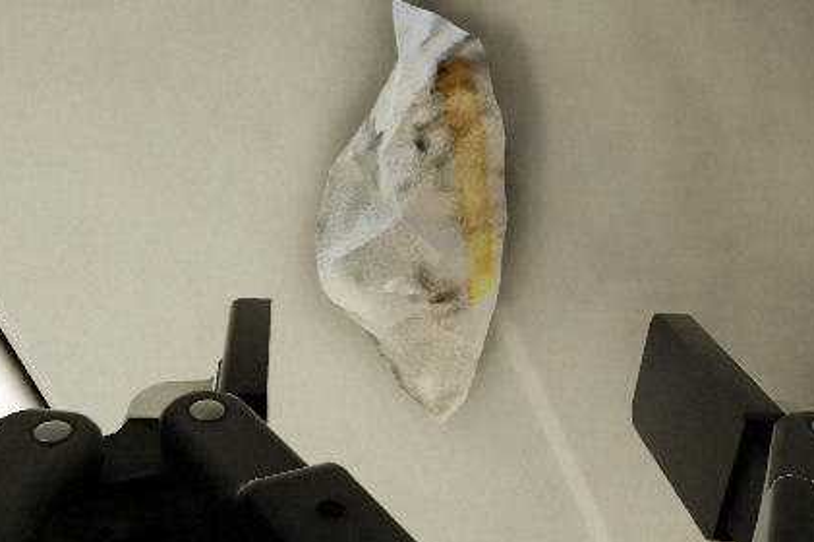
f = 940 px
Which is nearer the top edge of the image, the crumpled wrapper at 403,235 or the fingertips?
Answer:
the crumpled wrapper at 403,235
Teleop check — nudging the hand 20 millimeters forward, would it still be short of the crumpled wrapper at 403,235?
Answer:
yep
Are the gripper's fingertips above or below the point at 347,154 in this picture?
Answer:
below
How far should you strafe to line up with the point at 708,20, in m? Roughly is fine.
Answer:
0.06 meters to the right
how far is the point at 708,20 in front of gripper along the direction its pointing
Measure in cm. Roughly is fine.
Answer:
6 centimeters
